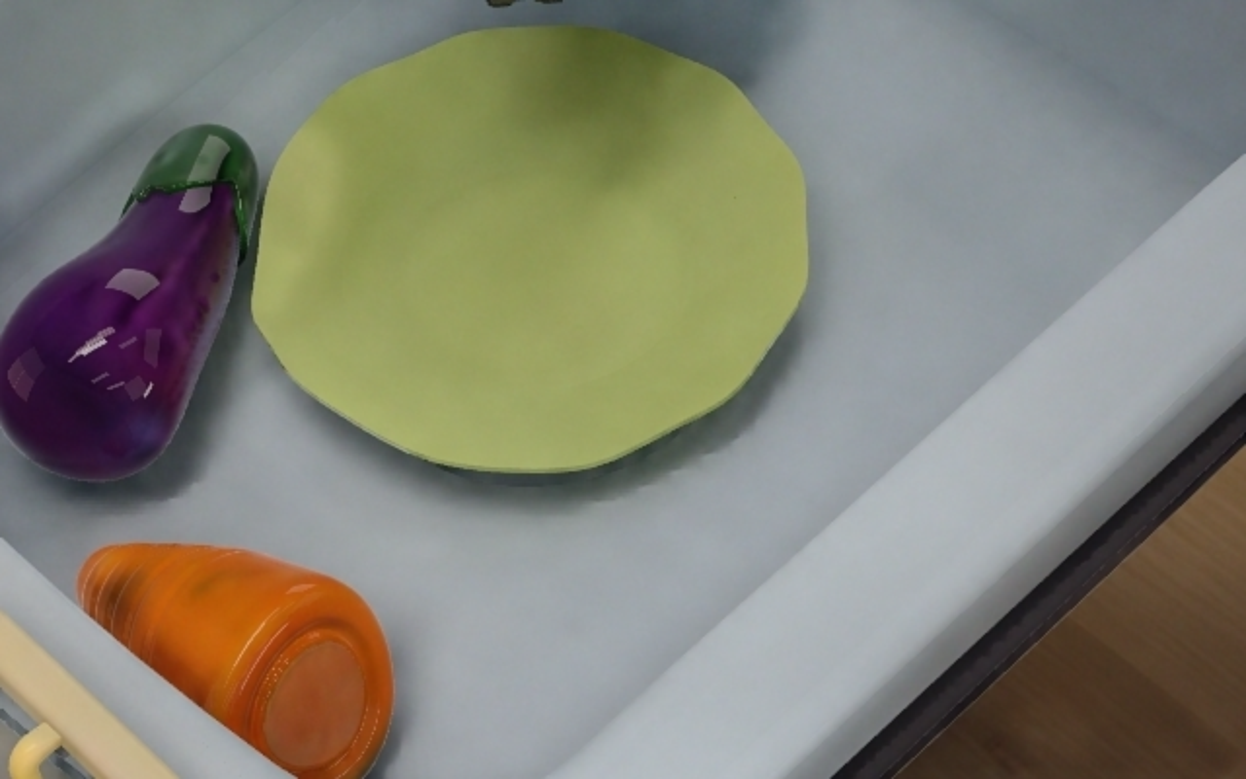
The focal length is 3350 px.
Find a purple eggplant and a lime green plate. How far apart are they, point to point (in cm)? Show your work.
Purple eggplant: pixel (92, 413), depth ≈ 46.7 cm
Lime green plate: pixel (598, 230), depth ≈ 50.6 cm
Difference in the image plane ≈ 7.5 cm
Depth difference = 50.6 − 46.7 = 3.9 cm
Distance = √(difference in the image plane² + depth difference²) = √(7.5² + 3.9²) = 8.5 cm
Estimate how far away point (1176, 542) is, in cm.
57.3
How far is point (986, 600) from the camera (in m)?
0.41
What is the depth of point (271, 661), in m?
0.43
